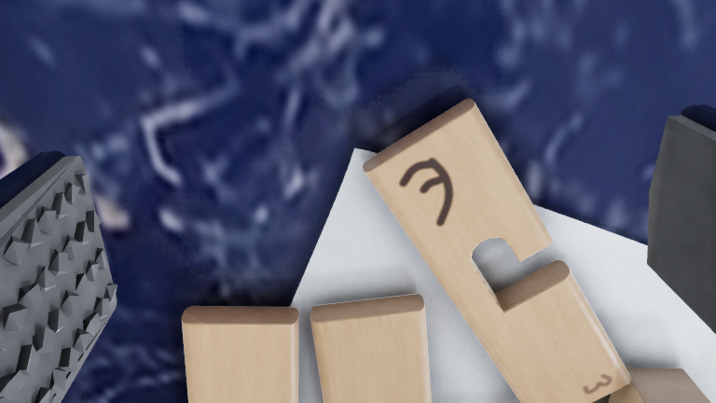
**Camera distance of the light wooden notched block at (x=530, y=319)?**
0.155 m

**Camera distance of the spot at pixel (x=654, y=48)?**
0.142 m

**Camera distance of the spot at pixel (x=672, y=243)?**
0.089 m

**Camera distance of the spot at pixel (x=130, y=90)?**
0.140 m

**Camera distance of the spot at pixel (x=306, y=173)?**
0.150 m

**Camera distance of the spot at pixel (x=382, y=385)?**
0.161 m

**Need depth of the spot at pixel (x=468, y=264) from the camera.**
0.148 m

